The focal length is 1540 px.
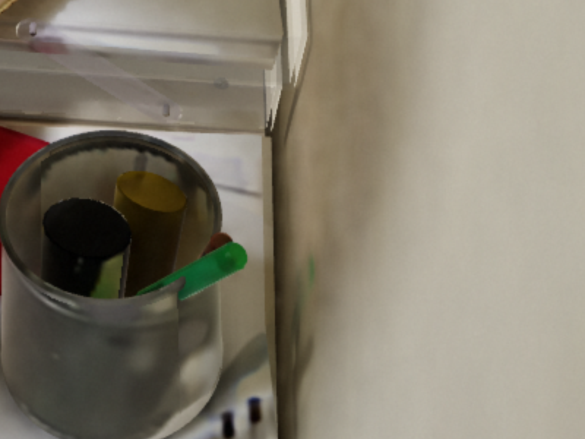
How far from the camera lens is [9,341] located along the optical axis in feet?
1.988

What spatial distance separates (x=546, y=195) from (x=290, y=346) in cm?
36.8

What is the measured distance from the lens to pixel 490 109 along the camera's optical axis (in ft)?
1.247

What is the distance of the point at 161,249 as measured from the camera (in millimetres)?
615

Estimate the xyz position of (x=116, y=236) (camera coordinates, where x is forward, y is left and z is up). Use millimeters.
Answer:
(580, 67, -6)

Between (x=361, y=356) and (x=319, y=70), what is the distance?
0.175 metres

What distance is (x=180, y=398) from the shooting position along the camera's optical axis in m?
0.614

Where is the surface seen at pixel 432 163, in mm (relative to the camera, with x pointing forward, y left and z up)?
(439, -40, 16)

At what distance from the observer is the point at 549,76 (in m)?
0.335

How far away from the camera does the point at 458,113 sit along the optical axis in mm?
412

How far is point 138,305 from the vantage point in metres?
0.553

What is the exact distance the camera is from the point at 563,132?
322 millimetres

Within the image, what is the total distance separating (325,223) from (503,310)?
262mm

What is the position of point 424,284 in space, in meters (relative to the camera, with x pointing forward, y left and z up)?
(0.437, -0.037, -0.018)

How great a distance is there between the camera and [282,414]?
27.47 inches
